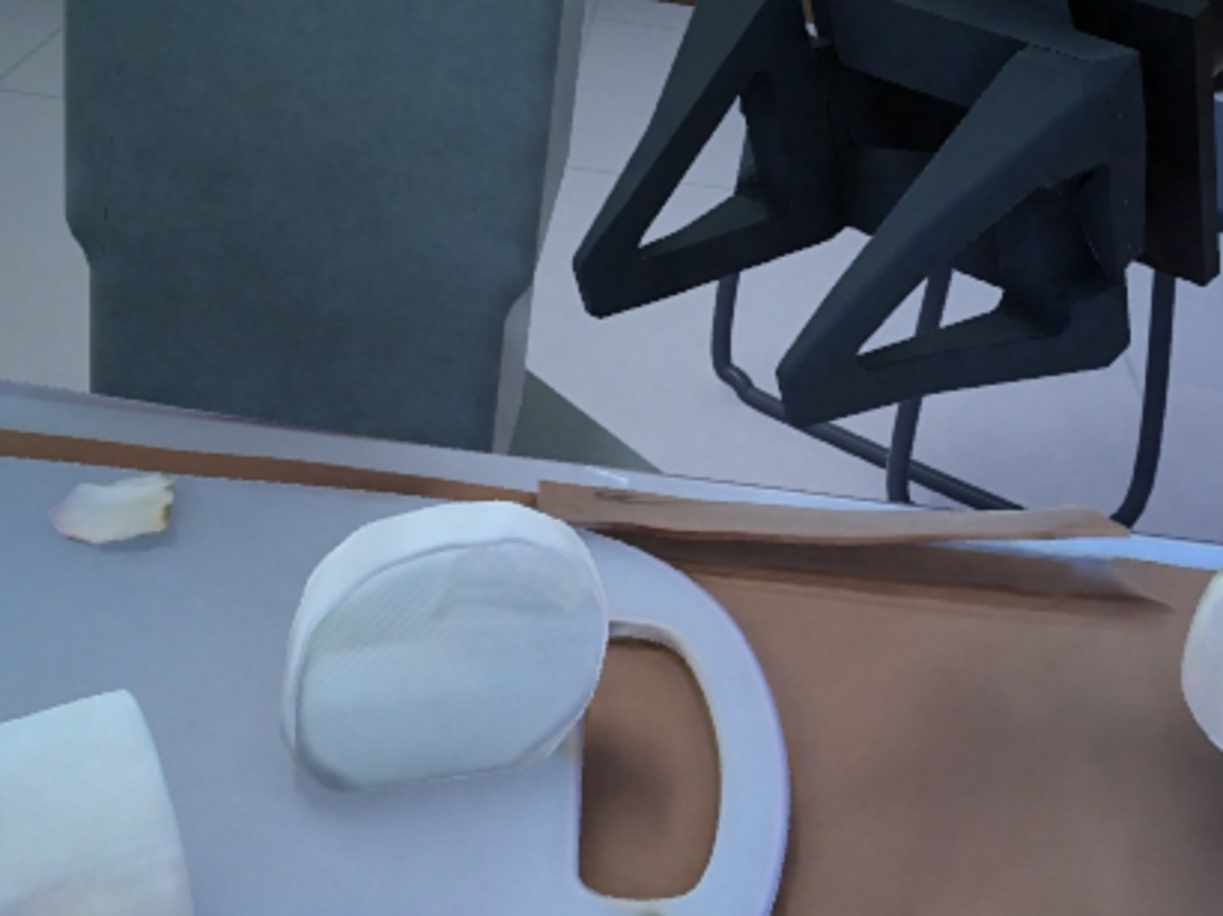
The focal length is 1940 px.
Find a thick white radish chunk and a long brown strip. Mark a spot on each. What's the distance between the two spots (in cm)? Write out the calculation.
Thick white radish chunk: at (371, 672), depth: about 39.6 cm
Long brown strip: at (669, 514), depth: about 52.5 cm
Gap in the image plane: about 5.4 cm
Depth gap = 52.5 - 39.6 = 12.9 cm
Total distance = sqrt(gap in the image plane^2 + depth gap^2) = sqrt(5.4^2 + 12.9^2) = 14.0 cm
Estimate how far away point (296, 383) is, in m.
0.787
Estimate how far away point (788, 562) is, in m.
0.528
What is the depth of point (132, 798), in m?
0.322
